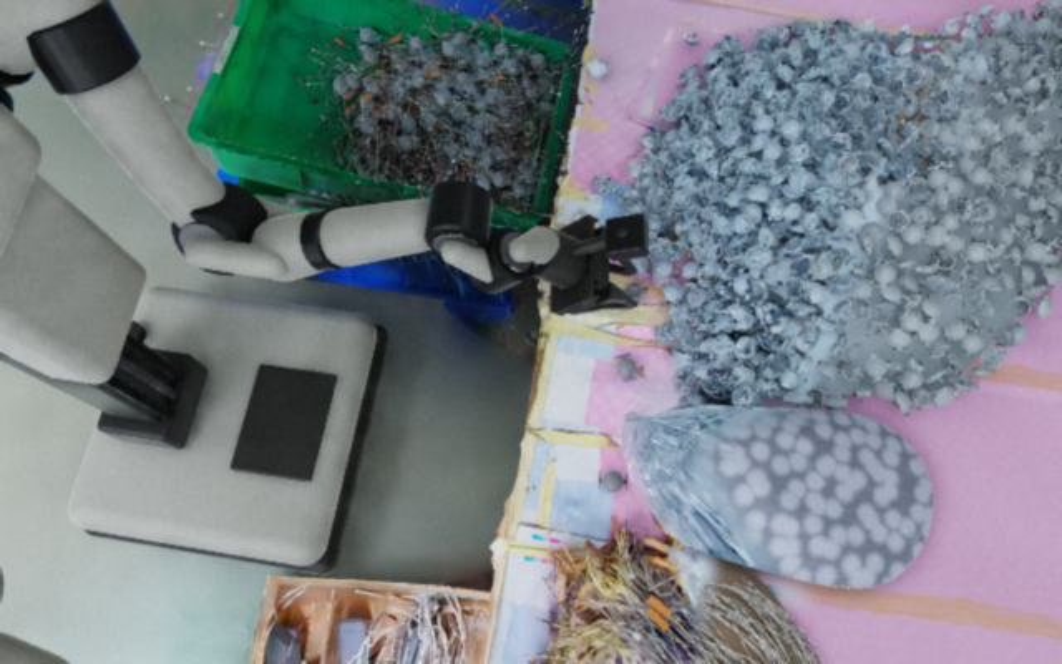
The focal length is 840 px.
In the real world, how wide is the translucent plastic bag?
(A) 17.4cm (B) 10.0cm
A

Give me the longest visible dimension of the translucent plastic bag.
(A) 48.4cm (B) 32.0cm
B

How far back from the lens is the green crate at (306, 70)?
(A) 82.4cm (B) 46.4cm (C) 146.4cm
C

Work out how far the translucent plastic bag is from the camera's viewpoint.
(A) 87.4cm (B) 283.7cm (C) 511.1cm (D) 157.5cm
A

